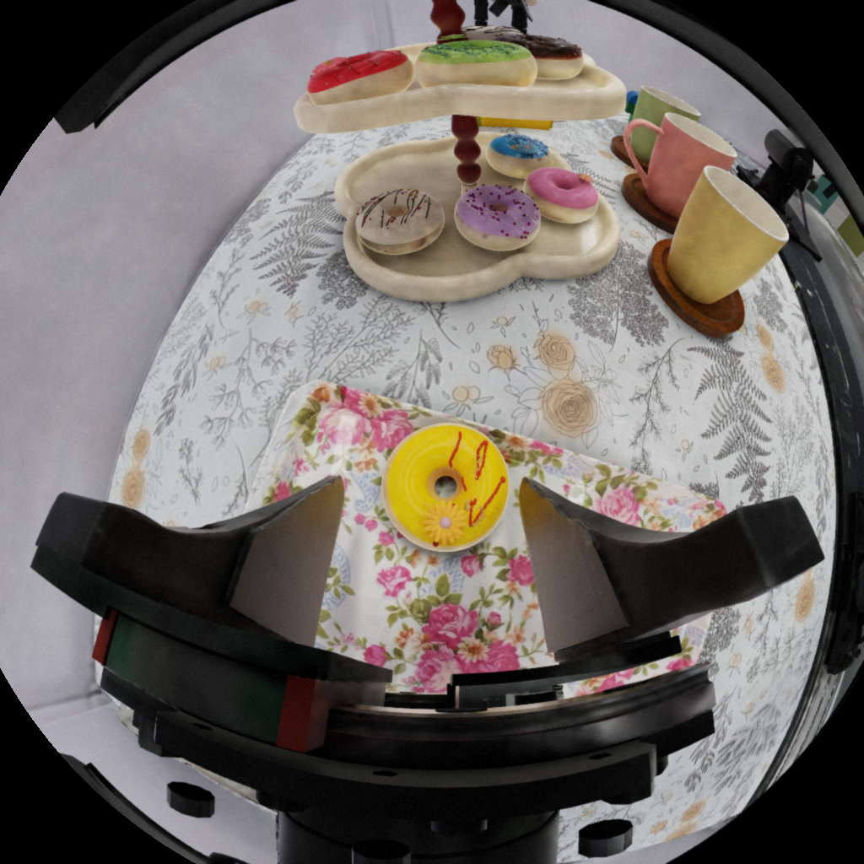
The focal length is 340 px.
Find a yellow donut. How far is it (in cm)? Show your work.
Pixel: (467, 466)
Endpoints: (445, 422), (445, 551)
Size in pixels = 551 - 422 = 129 px
Actual size ≈ 6.6 cm
Distance from the camera = focal length × actual size / size in pixels = 340 × 6.6 / 129 = 17.4 cm
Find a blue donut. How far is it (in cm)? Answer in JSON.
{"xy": [518, 161], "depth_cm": 25.0}
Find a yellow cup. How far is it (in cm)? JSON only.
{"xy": [708, 258], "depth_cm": 16.8}
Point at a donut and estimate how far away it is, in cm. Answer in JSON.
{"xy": [398, 214], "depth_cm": 24.1}
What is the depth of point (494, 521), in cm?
16.2
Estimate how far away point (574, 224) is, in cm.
24.9
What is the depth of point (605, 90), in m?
0.095
